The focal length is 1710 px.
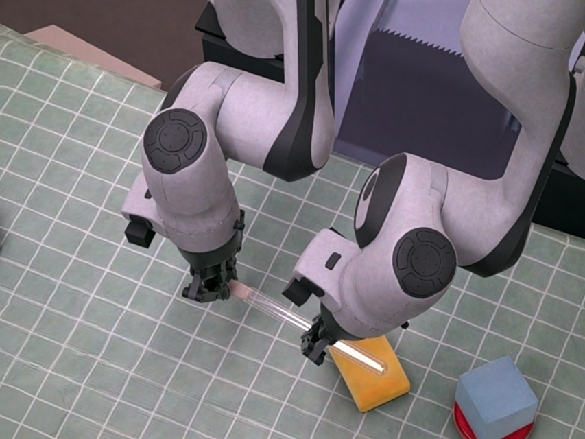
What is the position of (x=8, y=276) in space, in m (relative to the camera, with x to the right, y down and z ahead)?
(-0.363, 0.073, 2.190)

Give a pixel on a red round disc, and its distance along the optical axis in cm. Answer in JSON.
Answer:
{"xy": [461, 421], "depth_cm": 206.9}

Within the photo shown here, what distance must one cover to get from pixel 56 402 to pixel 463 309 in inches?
20.45

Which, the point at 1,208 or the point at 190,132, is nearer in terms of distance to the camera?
the point at 190,132

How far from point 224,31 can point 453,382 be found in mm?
596

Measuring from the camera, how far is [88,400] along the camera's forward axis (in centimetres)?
210.5

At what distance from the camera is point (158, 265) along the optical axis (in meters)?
2.192

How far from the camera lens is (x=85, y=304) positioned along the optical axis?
216.7 centimetres

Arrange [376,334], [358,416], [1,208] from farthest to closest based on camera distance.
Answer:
[1,208], [358,416], [376,334]

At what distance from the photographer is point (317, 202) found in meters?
2.232

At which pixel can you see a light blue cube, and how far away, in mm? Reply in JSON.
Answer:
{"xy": [491, 408], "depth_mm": 2003}

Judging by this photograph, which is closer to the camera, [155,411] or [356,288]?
[356,288]

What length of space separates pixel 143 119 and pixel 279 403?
453 mm

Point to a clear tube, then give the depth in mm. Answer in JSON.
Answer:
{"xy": [283, 313], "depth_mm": 2045}

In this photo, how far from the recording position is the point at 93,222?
2.225 meters

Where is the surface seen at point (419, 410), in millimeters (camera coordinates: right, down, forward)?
(155, 233, 2091)

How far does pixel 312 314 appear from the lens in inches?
84.83

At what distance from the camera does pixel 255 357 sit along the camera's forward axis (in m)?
2.127

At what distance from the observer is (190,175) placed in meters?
1.776

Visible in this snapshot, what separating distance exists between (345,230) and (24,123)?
0.461m
